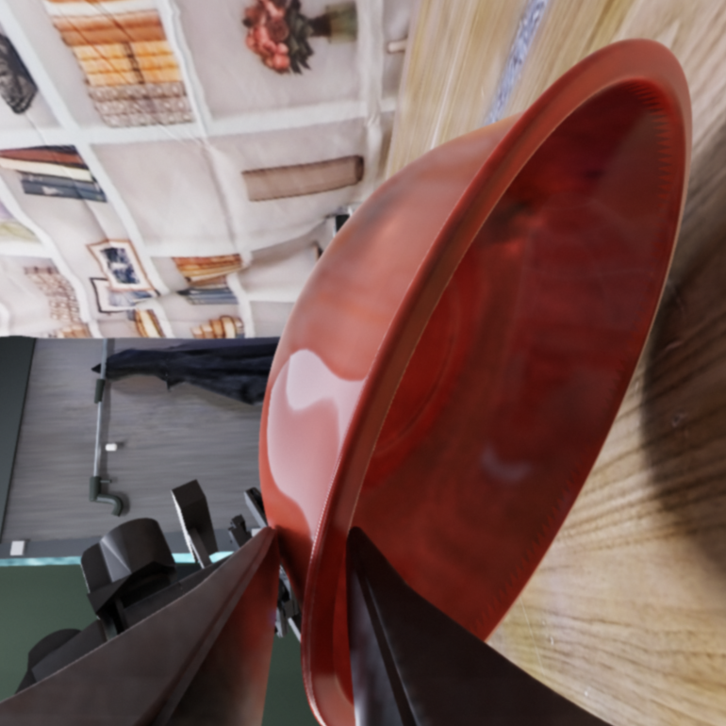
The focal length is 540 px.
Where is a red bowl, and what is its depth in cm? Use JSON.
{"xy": [506, 303], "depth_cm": 19.0}
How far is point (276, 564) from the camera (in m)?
0.105
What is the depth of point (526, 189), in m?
0.156
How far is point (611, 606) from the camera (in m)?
0.219
